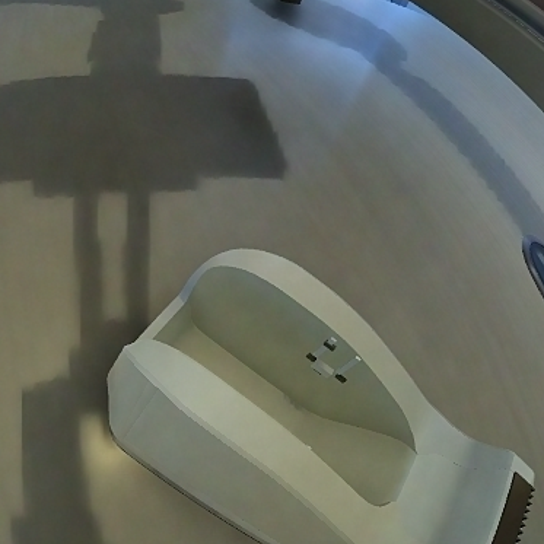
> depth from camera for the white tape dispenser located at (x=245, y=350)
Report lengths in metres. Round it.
around 0.10 metres
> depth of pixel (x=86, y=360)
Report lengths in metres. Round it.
around 0.11 metres
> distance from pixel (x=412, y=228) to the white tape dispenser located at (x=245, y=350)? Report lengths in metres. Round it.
around 0.13 metres
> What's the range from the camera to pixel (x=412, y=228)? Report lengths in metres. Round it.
around 0.19 metres
